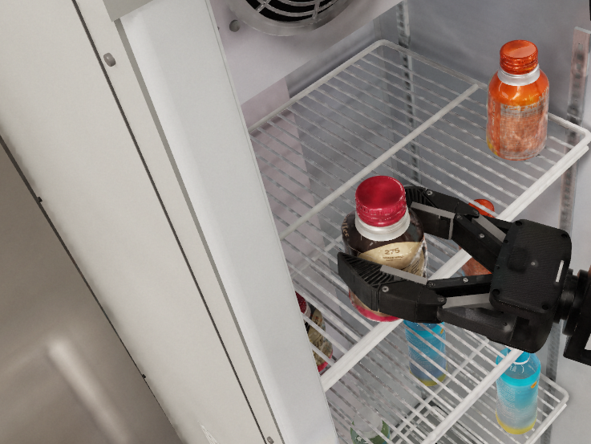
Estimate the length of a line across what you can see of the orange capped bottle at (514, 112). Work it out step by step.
Real size ≈ 6.3 cm
Opposite edges: (486, 112), (547, 112)
Apparent size = 547 - 486 = 61 px
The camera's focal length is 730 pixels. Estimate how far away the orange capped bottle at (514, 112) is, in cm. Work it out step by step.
Depth = focal length * real size / apparent size = 730 * 6.3 / 61 = 75.4 cm
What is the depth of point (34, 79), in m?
0.491
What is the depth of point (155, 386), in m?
1.043
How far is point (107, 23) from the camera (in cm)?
31.3
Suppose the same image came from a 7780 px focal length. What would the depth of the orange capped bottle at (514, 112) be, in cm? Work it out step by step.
Depth = focal length * real size / apparent size = 7780 * 6.3 / 61 = 803.5 cm
